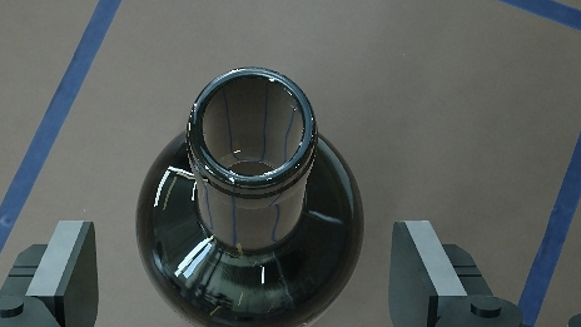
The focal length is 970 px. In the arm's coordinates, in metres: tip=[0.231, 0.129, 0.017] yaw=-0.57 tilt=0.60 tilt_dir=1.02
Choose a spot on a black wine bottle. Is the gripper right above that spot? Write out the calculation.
Black wine bottle: at (269, 213)
Spot straight below the gripper: (244, 308)
Gap right in the image ≈ 0.006 m
Gap up in the image ≈ 0.015 m
Image right, in the arm's axes = (cos(yaw), sin(yaw)) = (cos(-0.57), sin(-0.57)) = (0.842, -0.540)
Image up, in the arm's axes = (-sin(yaw), cos(yaw)) = (0.540, 0.842)
Move = gap right × image right + gap up × image up = 0.006 × (0.842, -0.540) + 0.015 × (0.540, 0.842) = (0.013, 0.009) m
Target = tip + move = (0.231, 0.129) + (0.013, 0.009) = (0.244, 0.138) m
Length of the move = √(0.013² + 0.009²) = 0.016 m
Lined up (within 0.02 m)? 0.016 < 0.02, so yes
